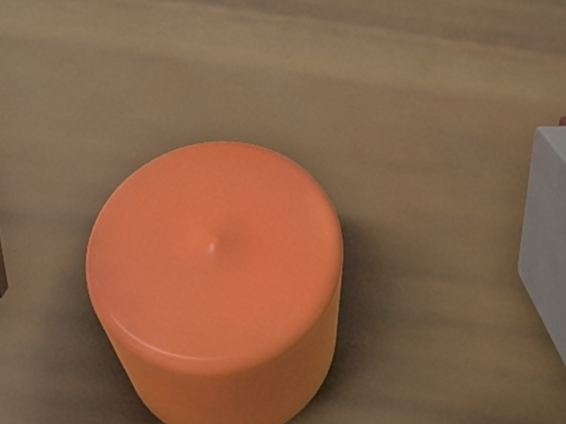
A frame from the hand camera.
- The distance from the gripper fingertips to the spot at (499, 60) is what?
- 6 cm
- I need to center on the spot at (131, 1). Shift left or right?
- left
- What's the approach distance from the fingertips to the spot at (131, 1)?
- 6 cm
